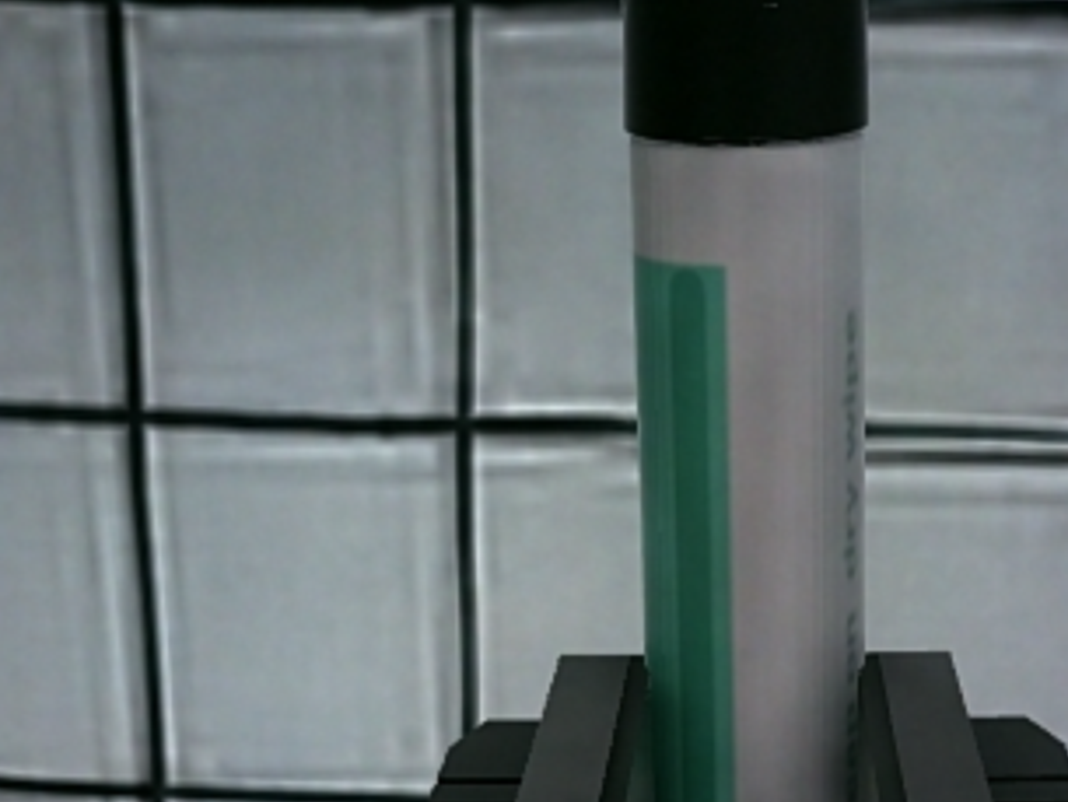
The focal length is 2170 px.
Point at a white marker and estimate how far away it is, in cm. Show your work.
Location: (740, 625)
Endpoints: (646, 665), (864, 658)
Size in the image = sqrt((864 - 646)^2 + (665 - 658)^2) = 218 px
Actual size: about 1.5 cm
Distance from the camera = focal length * actual size / size in the image = 2170 * 1.5 / 218 = 14.9 cm
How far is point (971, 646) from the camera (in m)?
0.249
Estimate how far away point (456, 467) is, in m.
0.246
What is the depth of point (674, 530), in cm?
14.3
